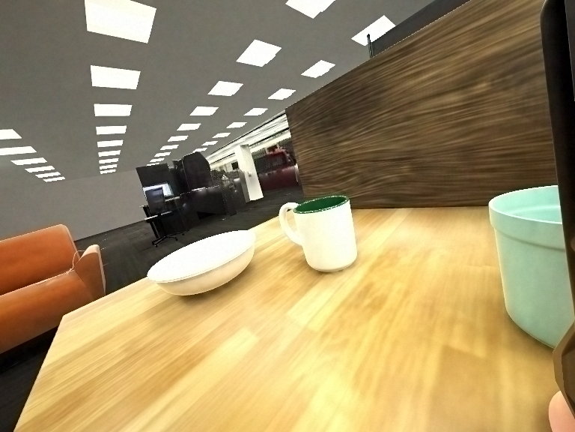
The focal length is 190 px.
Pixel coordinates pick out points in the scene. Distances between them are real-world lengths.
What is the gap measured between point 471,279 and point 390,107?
0.319m

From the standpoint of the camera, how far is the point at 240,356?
0.531 ft

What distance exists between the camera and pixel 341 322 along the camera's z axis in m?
0.169

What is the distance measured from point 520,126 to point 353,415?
1.316 feet

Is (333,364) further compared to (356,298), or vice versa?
(356,298)

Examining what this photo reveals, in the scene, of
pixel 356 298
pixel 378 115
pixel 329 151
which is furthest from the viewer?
pixel 329 151

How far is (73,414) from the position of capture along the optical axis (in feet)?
0.490

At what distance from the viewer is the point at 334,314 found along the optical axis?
0.591 ft

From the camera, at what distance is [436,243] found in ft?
0.824

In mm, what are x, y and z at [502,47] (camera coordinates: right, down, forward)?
(283, -222, 257)

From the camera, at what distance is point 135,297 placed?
31.7cm

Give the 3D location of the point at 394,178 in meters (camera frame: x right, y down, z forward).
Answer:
(0.219, -0.076, 0.398)

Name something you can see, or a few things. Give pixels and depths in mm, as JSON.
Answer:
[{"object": "white mug", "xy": [335, 224], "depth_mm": 226}, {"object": "white bowl", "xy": [212, 268], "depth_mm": 233}]

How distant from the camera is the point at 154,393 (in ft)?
0.490

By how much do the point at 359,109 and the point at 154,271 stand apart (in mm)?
466

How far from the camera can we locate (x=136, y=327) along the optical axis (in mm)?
237

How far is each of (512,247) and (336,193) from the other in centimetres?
39.7

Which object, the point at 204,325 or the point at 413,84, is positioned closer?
the point at 204,325
